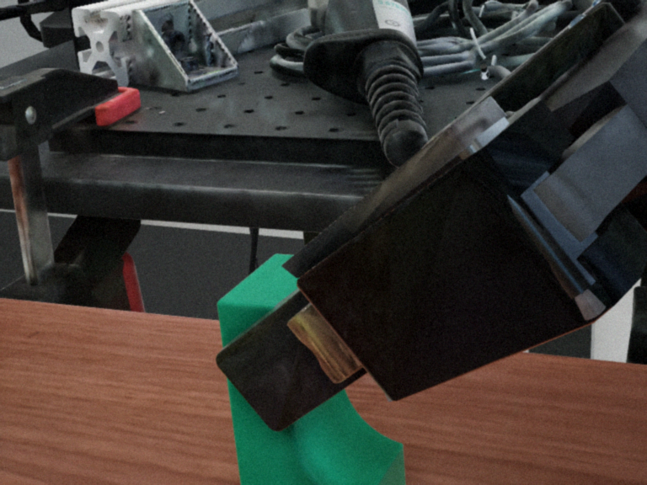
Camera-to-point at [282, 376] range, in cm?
Approximately 21 cm.
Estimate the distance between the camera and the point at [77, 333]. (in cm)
Approximately 36 cm.
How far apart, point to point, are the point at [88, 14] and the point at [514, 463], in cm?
Approximately 37 cm.
